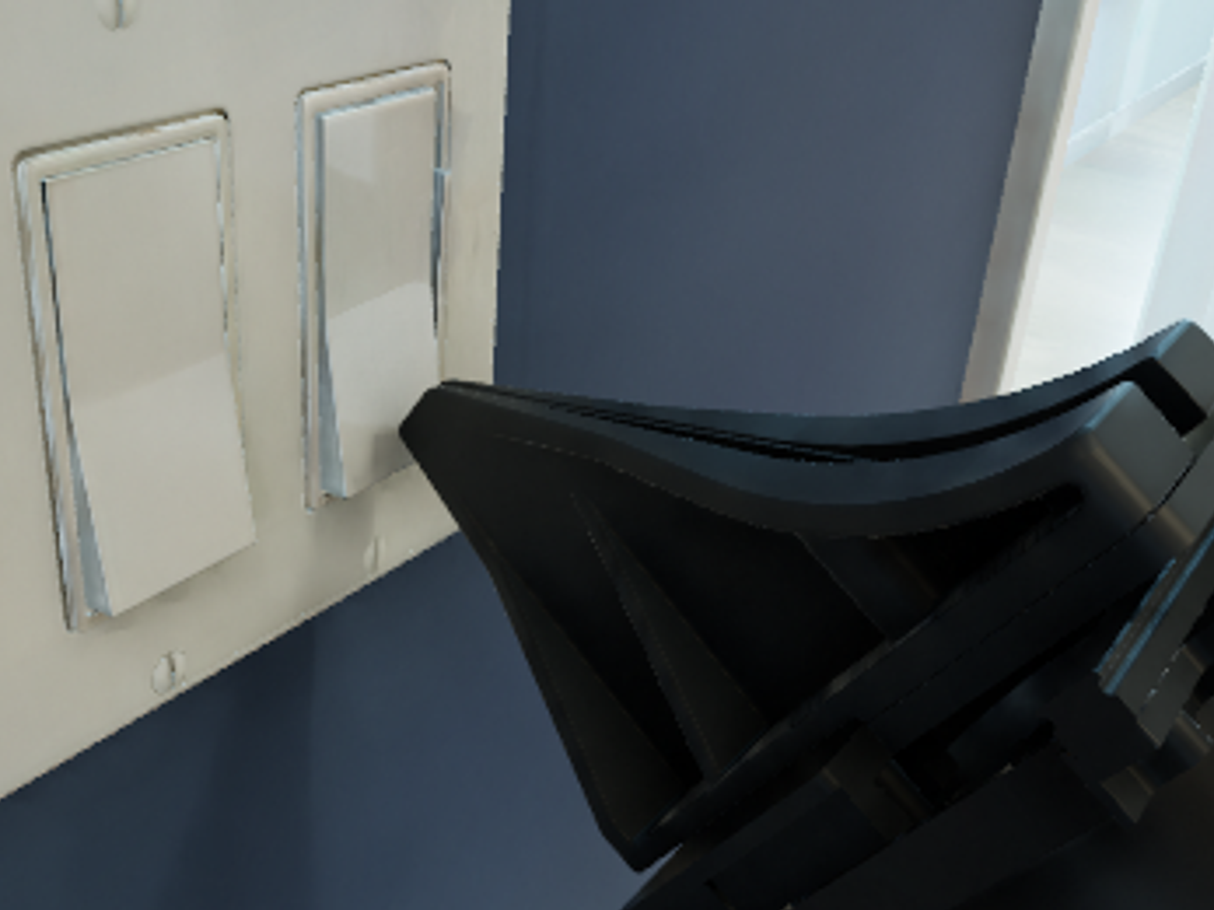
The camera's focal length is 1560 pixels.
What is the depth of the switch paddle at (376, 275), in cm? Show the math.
Real size ≈ 6.1 cm
Endpoints: (373, 98), (380, 482)
Size in the image = √((380 − 373)² + (482 − 98)²) = 384 px
Depth = focal length × real size ÷ size in the image = 1560 × 6.1 ÷ 384 = 24.8 cm
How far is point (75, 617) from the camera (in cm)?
21.3
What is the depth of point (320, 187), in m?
0.224
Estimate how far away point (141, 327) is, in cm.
20.5
